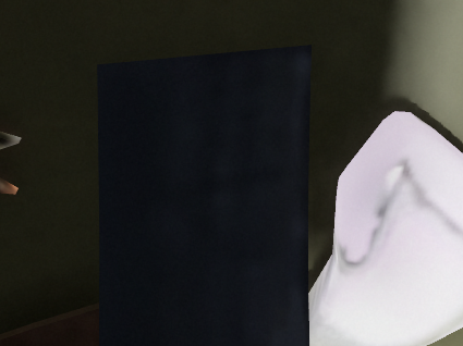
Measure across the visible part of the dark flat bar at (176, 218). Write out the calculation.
Real span ≈ 2.6 cm
Opposite edges: (99, 218), (308, 218)
Span in the image = 308 - 99 = 209 px
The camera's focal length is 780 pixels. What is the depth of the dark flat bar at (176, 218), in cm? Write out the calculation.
Depth = focal length * real span / span in the image = 780 * 2.6 / 209 = 9.7 cm
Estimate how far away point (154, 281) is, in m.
0.097
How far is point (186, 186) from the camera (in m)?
0.096
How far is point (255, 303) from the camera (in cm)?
9.7
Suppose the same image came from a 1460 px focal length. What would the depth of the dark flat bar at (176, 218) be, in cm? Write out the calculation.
Depth = focal length * real span / span in the image = 1460 * 2.6 / 209 = 18.2 cm
